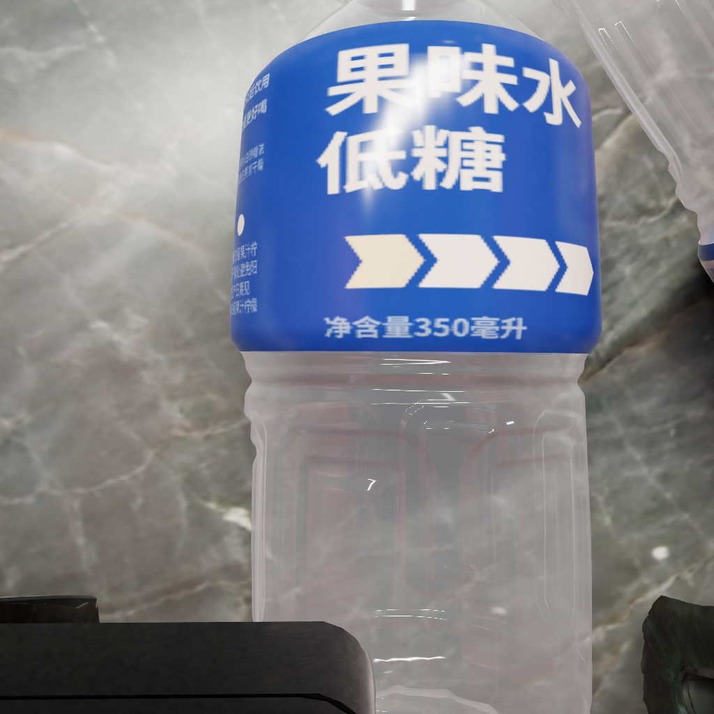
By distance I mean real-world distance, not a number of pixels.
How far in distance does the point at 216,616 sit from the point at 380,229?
106mm

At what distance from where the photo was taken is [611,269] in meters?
0.157

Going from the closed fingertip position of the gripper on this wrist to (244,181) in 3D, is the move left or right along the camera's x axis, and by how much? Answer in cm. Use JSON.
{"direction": "left", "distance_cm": 2.0}

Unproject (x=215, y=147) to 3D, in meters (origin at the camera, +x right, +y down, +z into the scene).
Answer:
(-0.032, -0.048, 0.160)

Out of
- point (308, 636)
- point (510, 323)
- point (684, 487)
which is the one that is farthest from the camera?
point (684, 487)

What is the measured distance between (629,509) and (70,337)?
132 millimetres

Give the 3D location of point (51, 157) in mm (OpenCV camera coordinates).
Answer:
(-70, -46, 161)

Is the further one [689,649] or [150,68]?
[150,68]

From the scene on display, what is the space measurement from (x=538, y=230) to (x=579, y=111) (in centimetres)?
2.2

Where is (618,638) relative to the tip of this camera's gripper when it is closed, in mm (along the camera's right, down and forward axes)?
(56, 14, 37)

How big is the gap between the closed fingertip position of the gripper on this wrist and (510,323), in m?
0.062

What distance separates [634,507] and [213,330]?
0.337ft

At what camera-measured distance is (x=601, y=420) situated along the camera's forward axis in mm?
157

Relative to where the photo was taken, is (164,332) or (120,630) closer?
(120,630)

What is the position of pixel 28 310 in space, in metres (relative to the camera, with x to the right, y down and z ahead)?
(-0.075, -0.011, 0.161)

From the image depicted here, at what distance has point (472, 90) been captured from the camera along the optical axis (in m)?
0.096

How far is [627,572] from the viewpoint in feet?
0.516

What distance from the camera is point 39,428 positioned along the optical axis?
0.161 m

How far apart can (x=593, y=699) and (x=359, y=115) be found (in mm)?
136

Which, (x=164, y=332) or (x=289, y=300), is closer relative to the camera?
(x=289, y=300)

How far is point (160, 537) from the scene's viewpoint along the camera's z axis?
16.0 cm

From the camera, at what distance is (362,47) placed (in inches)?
3.82

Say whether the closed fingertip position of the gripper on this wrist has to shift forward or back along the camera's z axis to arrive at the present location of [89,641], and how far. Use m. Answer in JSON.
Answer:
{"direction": "back", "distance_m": 0.076}

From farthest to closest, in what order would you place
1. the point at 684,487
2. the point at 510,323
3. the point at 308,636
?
the point at 684,487 > the point at 510,323 > the point at 308,636

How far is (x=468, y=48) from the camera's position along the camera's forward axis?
96mm

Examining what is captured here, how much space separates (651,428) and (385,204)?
0.311 ft

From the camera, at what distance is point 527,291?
97mm
